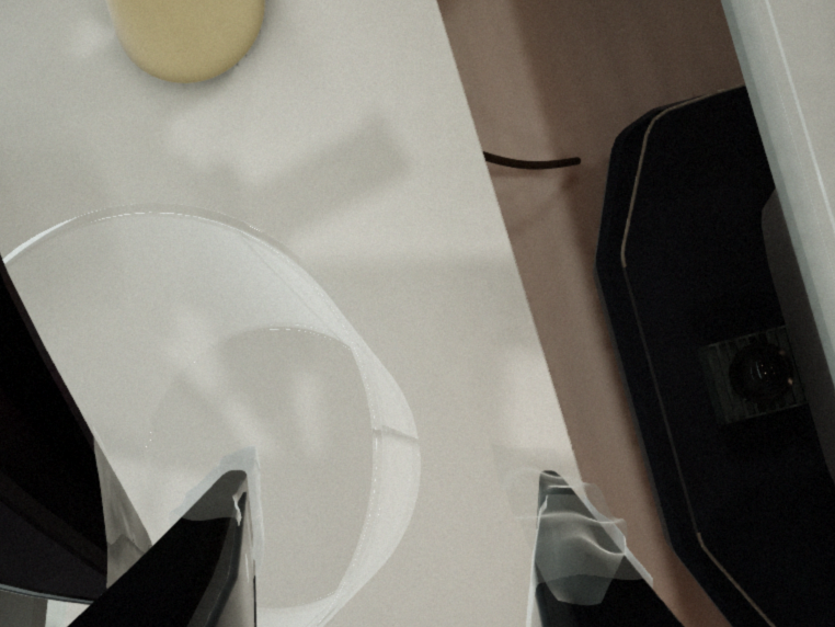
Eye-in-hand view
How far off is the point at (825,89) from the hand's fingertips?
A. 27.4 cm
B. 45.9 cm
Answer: A
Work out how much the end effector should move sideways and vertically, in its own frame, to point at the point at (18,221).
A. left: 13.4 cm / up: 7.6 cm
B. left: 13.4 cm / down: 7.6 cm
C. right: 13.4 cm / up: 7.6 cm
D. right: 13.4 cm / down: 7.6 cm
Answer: B
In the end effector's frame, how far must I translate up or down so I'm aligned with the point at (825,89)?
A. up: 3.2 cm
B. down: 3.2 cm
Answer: B
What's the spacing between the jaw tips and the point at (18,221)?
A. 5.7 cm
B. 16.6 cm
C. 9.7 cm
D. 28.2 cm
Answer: D
